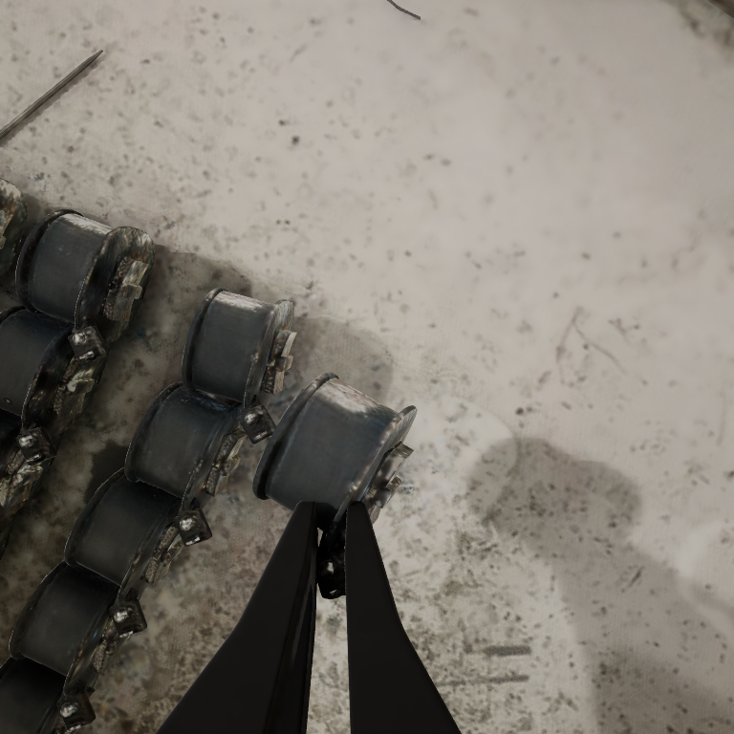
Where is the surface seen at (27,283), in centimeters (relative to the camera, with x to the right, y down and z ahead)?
(-9.1, -2.2, 16.3)

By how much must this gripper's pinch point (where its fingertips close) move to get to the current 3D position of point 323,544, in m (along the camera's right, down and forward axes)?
(-0.002, 0.004, -0.003)

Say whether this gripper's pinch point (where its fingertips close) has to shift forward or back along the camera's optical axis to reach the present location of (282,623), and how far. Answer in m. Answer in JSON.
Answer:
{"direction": "back", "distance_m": 0.036}

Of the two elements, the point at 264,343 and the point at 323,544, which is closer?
the point at 323,544

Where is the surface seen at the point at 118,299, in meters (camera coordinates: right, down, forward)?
(-0.069, -0.019, 0.169)

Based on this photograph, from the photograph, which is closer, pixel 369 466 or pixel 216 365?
pixel 369 466

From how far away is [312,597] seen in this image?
0.370 ft

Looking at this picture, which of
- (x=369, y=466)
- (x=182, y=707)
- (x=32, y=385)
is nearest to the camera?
(x=182, y=707)

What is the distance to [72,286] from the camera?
0.161 metres

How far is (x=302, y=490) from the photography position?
0.121 metres

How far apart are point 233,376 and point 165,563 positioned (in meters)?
0.057

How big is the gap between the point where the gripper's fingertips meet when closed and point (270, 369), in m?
0.058

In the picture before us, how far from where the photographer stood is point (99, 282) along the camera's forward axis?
0.534ft

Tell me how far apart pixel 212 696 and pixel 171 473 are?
9.6 centimetres

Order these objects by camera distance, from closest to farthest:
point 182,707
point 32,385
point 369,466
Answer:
point 182,707 → point 369,466 → point 32,385

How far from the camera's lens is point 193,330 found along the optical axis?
0.160 m

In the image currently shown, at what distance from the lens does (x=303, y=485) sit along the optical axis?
0.121m

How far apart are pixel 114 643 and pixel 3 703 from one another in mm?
33

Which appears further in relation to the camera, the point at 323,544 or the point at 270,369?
the point at 270,369

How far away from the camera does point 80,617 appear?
0.546 ft

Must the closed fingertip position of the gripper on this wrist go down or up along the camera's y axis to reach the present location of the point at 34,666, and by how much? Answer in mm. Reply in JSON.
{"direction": "down", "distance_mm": 56}

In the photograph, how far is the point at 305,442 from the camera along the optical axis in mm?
120

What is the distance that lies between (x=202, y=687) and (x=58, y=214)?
136 millimetres

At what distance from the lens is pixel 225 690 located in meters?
0.076

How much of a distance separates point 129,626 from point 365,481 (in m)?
0.094

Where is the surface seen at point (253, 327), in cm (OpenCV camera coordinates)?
(-3.0, -1.1, 16.2)

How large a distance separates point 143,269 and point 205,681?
12.8cm
